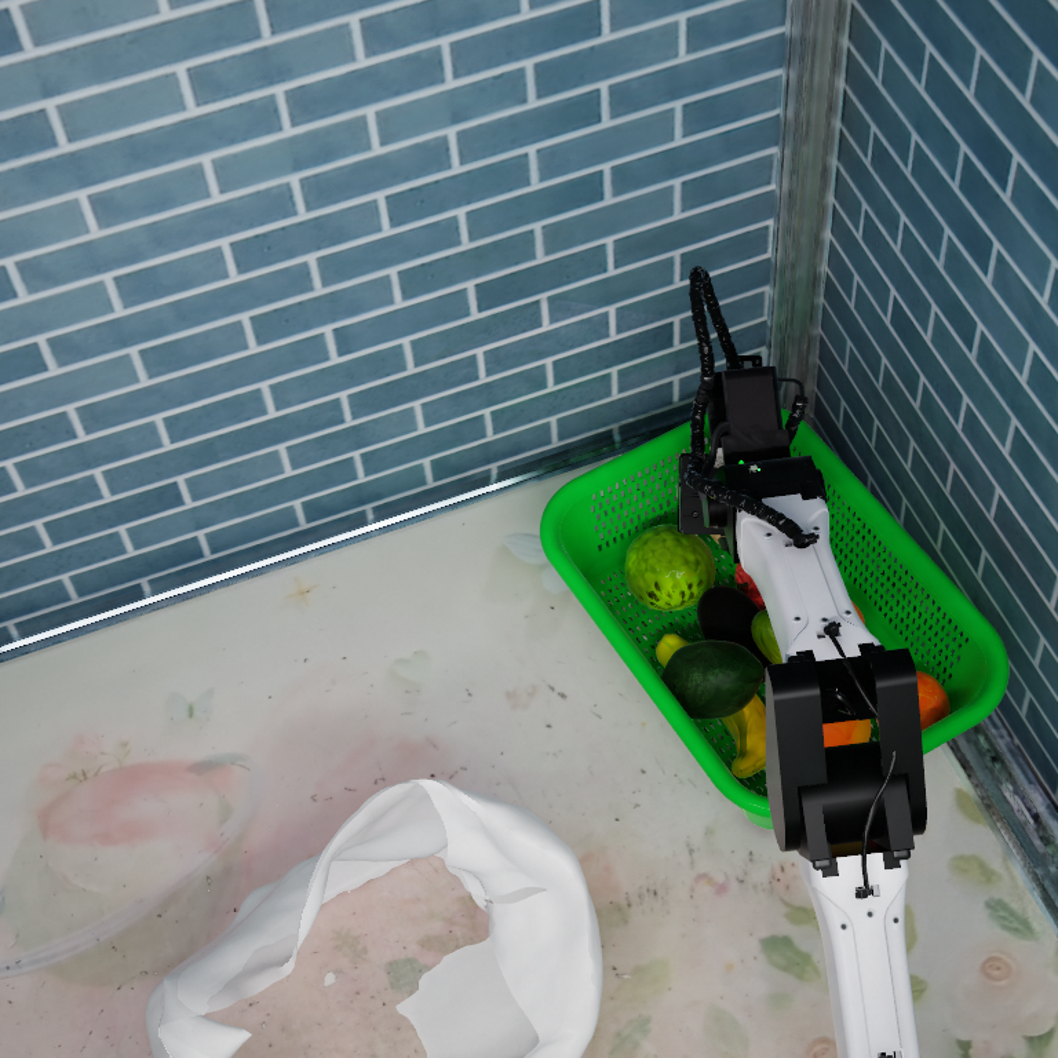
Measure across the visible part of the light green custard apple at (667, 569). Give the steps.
Real size ≈ 7.6 cm
Edge pixels: (637, 599), (700, 537)
Size in pixels = sqrt((700 - 637)^2 + (599 - 537)^2) = 88 px
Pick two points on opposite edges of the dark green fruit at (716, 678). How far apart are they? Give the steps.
Real size ≈ 6.8 cm
Edge pixels: (690, 643), (740, 710)
Size in pixels = sqrt((740 - 690)^2 + (710 - 643)^2) = 84 px
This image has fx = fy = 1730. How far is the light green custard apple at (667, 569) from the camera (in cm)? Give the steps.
Depth = focal length * real size / size in pixels = 1730 * 7.6 / 88 = 149.4 cm
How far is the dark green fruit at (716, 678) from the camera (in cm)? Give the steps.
Depth = focal length * real size / size in pixels = 1730 * 6.8 / 84 = 140.0 cm
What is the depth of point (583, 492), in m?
1.493
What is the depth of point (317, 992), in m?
1.336
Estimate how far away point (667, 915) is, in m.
1.355
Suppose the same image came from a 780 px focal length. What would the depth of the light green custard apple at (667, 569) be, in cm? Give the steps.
Depth = focal length * real size / size in pixels = 780 * 7.6 / 88 = 67.4 cm
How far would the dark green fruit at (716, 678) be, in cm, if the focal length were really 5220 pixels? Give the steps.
Depth = focal length * real size / size in pixels = 5220 * 6.8 / 84 = 422.6 cm
